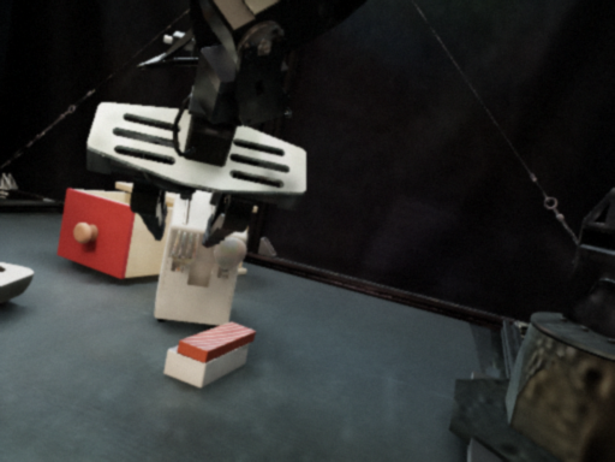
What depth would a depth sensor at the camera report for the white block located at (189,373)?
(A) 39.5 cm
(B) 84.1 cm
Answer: (A) 39.5 cm
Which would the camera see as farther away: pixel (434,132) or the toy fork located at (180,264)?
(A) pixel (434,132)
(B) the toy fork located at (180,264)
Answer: (A) pixel (434,132)
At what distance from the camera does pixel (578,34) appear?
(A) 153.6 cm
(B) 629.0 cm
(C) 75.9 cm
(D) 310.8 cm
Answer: (C) 75.9 cm
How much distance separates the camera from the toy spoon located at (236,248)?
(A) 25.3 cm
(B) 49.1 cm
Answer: (B) 49.1 cm
